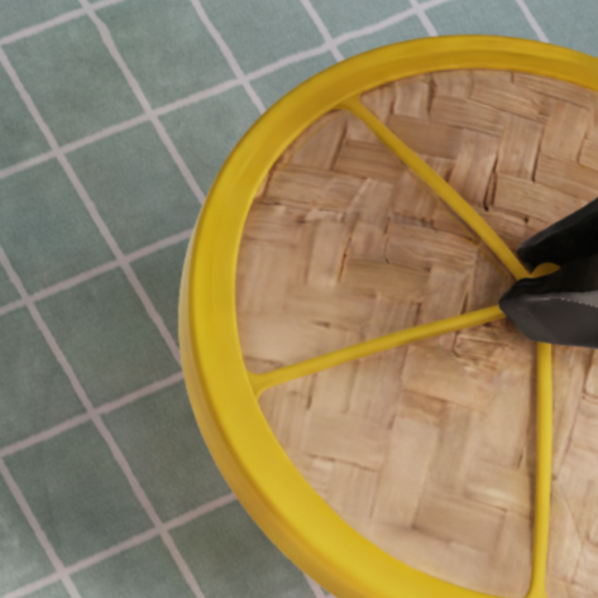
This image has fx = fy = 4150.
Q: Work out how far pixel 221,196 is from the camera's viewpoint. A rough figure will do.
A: approx. 1.3 m
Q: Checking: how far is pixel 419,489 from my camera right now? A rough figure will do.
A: approx. 1.3 m
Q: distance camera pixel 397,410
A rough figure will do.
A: approx. 1.3 m
